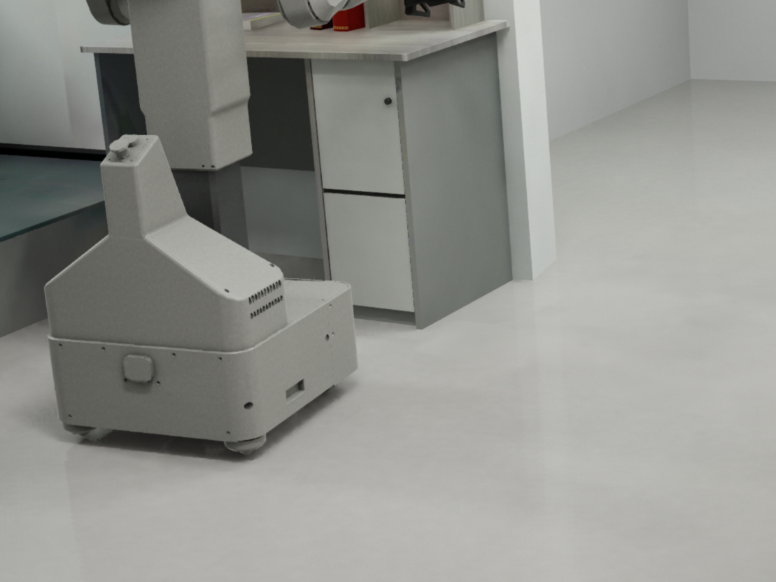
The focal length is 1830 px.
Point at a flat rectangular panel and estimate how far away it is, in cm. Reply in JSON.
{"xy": [362, 245], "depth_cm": 446.2}
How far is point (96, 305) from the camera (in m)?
3.731
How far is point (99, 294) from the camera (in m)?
3.721
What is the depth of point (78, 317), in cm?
376.1
